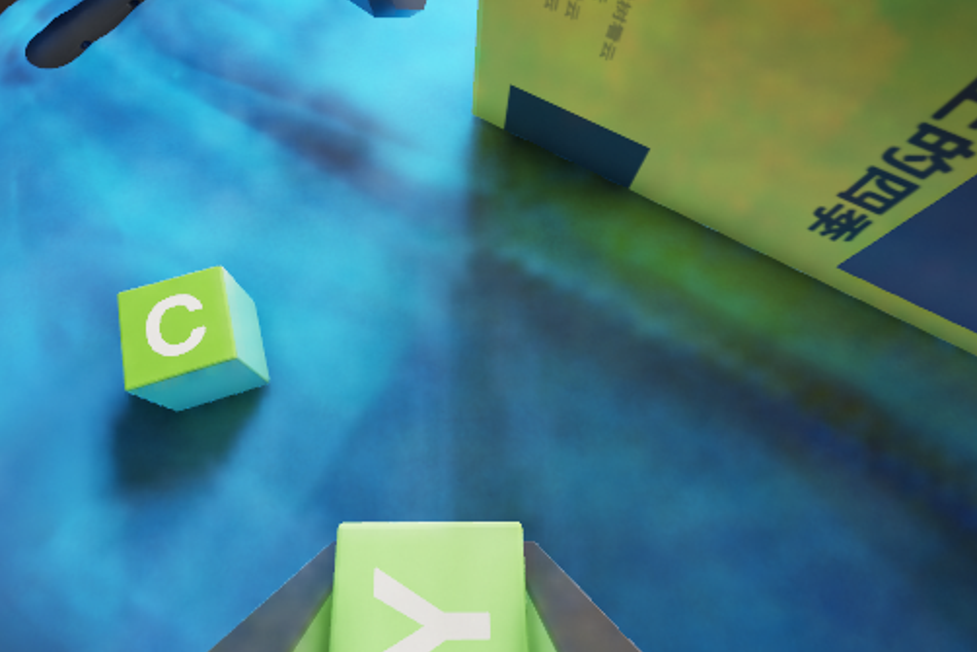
Query: what sideways move puts the gripper in line with the green cube located at (187, 343)? Tell me briefly.
Result: 6.7 cm left or so.
Query: In gripper-forward terms, how far away is the green cube located at (187, 343) from the tips? Tell me briefly.
Result: It's 5.0 cm.
Query: Before grasping, in my camera's picture, do I need to go up or down to point straight at the green cube located at (187, 343)? Tell me briefly.
Result: Direction: up.
